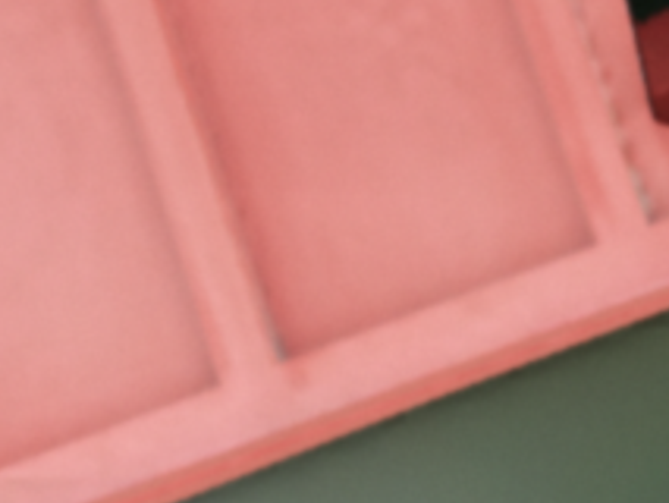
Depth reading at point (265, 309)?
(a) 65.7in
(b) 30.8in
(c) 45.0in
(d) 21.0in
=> d
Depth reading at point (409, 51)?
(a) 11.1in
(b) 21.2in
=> b
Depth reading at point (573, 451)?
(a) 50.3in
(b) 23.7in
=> b
